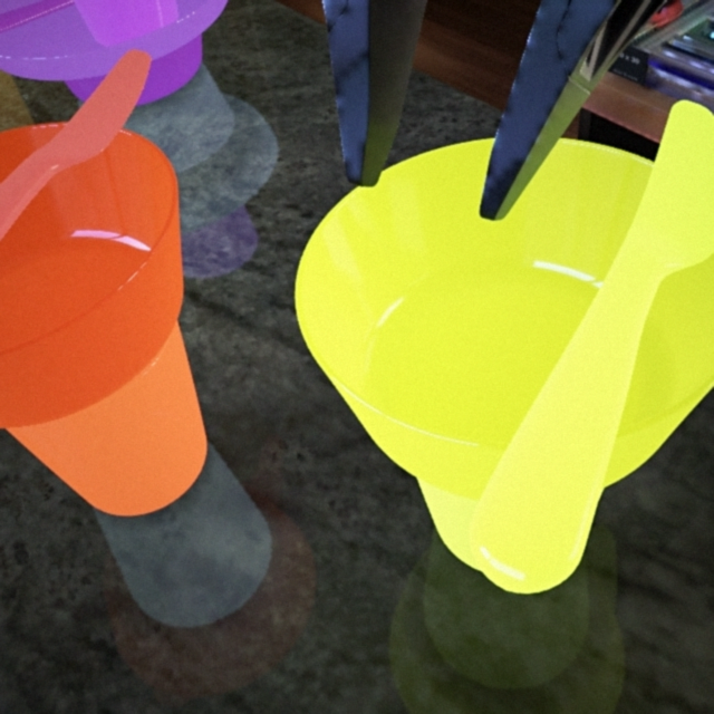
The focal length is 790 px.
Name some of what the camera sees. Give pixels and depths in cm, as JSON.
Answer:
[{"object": "pinkish-red plastic table knife", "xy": [125, 77], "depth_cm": 30.5}, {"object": "yellow plastic table knife", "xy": [550, 510], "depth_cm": 15.4}]

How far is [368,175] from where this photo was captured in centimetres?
19.4

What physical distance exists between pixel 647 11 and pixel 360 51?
6.7 cm

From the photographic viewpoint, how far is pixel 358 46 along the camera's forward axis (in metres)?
0.179

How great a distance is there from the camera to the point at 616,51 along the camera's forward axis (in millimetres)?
182

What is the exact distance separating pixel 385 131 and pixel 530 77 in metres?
0.042

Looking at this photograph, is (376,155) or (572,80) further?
(376,155)

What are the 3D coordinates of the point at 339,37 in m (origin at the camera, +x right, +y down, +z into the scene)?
(-0.004, -0.073, 0.180)

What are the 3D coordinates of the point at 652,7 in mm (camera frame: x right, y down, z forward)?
(68, -80, 181)

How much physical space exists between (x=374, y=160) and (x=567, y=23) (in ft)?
0.182

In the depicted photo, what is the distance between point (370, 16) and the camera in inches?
6.93

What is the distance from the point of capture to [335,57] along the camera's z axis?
18.3cm

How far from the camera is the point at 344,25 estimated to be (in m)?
0.179

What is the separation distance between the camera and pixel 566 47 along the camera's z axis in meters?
0.159

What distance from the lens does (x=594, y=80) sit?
181 millimetres

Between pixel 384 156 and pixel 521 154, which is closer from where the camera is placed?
pixel 521 154
